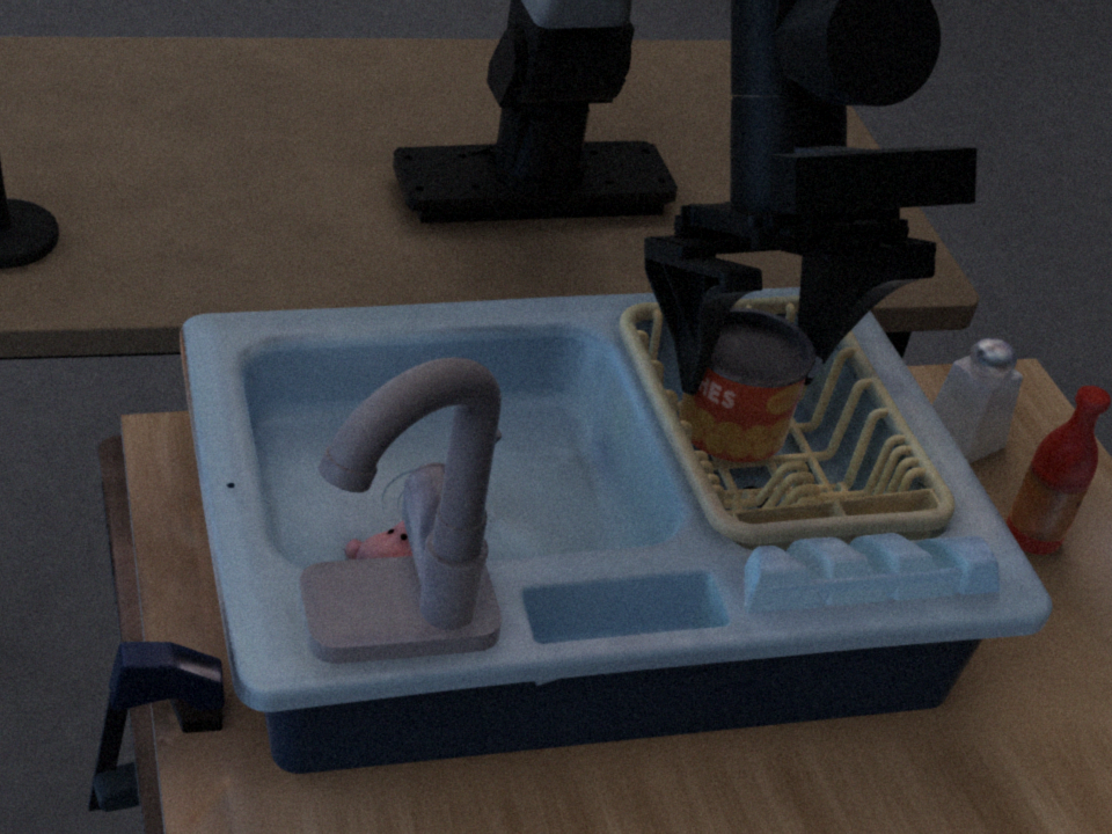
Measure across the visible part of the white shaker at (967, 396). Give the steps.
Real span ≈ 4.4 cm
Edge pixels: (940, 390), (1014, 408)
Span in the image = sqrt((1014 - 940)^2 + (408 - 390)^2) = 76 px
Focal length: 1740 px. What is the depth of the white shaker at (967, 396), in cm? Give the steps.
Depth = focal length * real span / span in the image = 1740 * 4.4 / 76 = 100.7 cm
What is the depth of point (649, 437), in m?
0.902
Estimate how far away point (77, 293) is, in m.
1.126
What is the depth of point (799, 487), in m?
0.886
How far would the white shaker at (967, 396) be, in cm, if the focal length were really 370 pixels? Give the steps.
Depth = focal length * real span / span in the image = 370 * 4.4 / 76 = 21.4 cm
